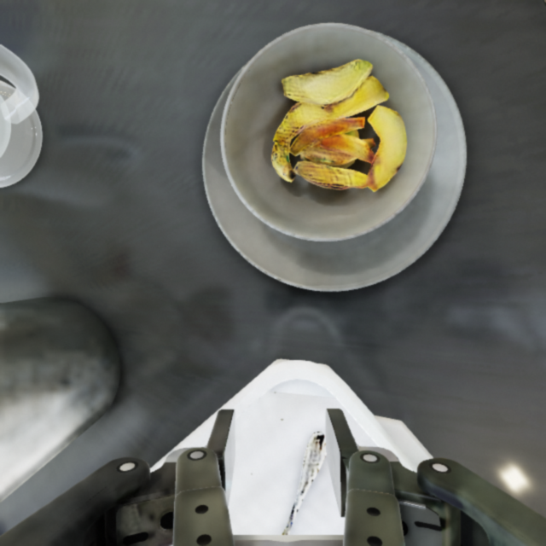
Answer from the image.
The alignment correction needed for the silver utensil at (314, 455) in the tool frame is 32mm right and 96mm down.
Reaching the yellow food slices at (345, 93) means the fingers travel 48mm right, 188mm up and 115mm forward.
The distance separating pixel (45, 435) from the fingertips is 175mm.
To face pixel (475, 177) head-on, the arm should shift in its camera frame up.
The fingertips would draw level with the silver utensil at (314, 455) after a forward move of 160mm.
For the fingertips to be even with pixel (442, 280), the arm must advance 155mm.
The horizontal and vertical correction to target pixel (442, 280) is 137mm right and 54mm up.
